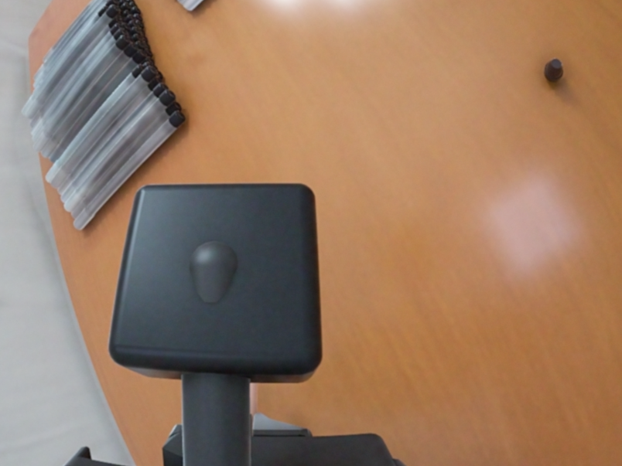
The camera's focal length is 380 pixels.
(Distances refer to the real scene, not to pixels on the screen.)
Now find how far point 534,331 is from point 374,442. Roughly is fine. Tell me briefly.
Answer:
Looks like 4 inches.
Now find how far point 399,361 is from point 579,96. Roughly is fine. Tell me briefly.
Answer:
Looks like 6 inches.
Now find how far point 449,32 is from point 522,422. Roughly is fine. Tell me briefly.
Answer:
Looks like 8 inches.
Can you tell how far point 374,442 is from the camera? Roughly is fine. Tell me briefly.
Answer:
Depth: 4 inches.
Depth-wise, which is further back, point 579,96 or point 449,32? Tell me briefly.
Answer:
Point 449,32 is the more distant one.
